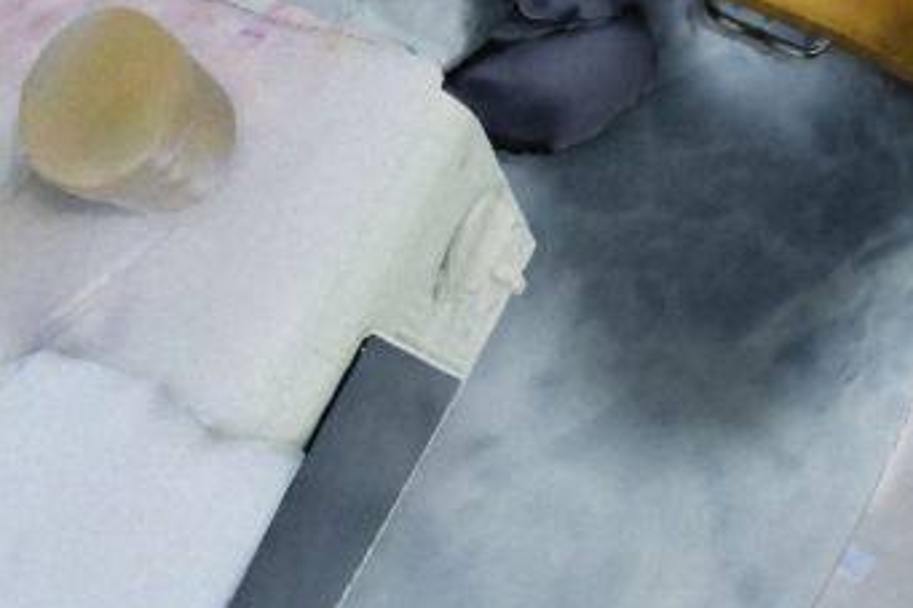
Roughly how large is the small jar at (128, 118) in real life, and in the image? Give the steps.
Physical span ≈ 5.7 cm
Endpoints: (89, 198), (171, 32)
Span in pixels = √((171 - 89)² + (198 - 32)²) = 185 px
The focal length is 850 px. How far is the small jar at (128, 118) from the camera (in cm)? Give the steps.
Depth = focal length · physical span / span in pixels = 850 · 5.7 / 185 = 26.2 cm
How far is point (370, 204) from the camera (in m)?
0.278
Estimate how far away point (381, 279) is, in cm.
28.4
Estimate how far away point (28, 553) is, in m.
0.264
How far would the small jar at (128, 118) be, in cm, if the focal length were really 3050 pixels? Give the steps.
Depth = focal length · physical span / span in pixels = 3050 · 5.7 / 185 = 94.0 cm
